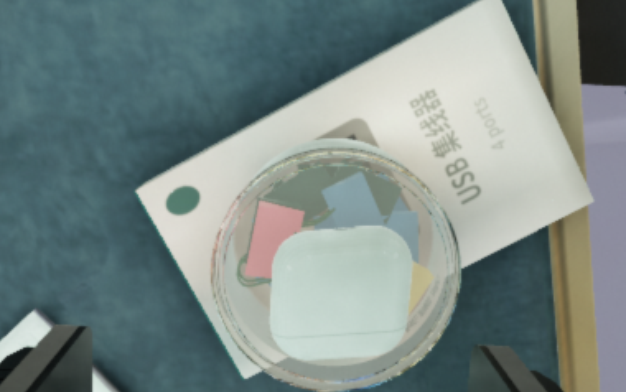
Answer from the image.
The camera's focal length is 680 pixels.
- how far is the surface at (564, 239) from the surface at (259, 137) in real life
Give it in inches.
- Around 6.8 in
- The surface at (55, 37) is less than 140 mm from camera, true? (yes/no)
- No
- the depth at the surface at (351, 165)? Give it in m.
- Around 0.269 m
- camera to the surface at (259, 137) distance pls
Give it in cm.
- Around 32.1 cm
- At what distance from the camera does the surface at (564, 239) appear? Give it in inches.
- Around 14.4 in
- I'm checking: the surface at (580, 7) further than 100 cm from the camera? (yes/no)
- No
